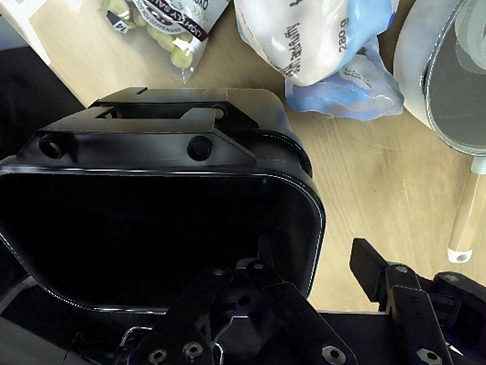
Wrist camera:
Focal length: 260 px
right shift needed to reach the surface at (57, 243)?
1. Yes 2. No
2
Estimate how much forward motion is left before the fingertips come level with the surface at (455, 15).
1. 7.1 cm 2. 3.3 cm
1
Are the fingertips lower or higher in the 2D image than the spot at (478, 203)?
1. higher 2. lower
2
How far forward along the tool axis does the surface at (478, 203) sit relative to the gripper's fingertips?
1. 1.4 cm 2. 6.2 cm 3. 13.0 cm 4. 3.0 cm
3
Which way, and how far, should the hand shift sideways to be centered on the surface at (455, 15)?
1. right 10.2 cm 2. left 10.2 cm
1
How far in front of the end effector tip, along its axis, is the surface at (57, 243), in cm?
1.8 cm.
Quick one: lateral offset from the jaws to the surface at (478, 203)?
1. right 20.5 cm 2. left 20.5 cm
1
